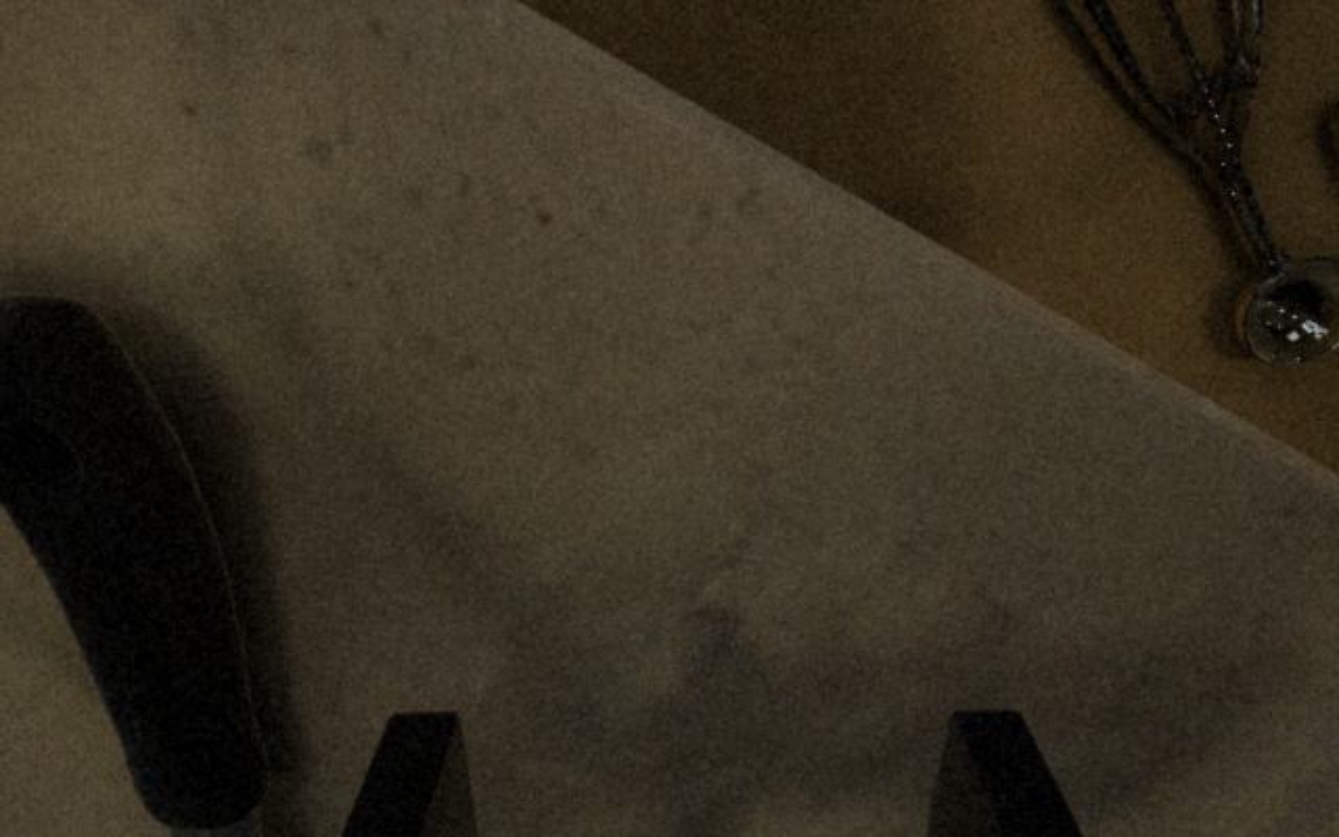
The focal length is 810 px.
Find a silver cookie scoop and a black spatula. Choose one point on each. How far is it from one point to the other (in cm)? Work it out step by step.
Silver cookie scoop: pixel (1275, 308), depth ≈ 32.4 cm
Black spatula: pixel (120, 496), depth ≈ 13.2 cm
Difference across the image ≈ 33.9 cm
Depth difference = 32.4 − 13.2 = 19.2 cm
Total distance = √(difference across the image² + depth difference²) = √(33.9² + 19.2²) = 39.0 cm
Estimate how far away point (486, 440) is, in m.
0.150
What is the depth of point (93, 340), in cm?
12.4
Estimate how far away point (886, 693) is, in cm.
17.8
